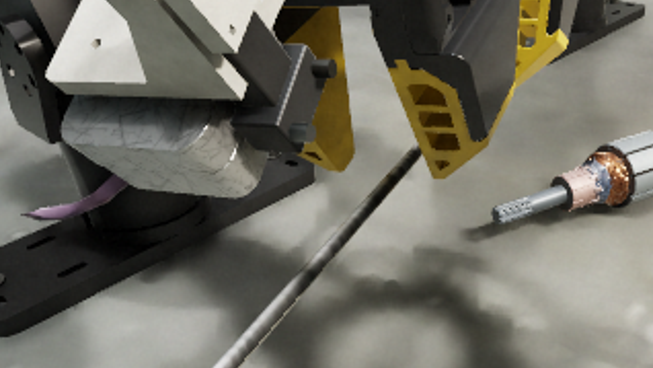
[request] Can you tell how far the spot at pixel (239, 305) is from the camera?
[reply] 0.315 m
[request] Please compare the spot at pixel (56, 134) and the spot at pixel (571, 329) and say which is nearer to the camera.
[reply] the spot at pixel (571, 329)
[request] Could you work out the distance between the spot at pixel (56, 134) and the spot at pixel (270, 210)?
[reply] 0.122 m
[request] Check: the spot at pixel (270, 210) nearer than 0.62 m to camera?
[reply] yep
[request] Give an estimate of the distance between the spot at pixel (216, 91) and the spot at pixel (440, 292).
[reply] 0.198 m
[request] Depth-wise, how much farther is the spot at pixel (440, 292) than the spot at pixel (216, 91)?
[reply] 0.167 m
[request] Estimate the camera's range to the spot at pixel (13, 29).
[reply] 0.290 m
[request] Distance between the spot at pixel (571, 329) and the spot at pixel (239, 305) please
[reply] 0.161 m
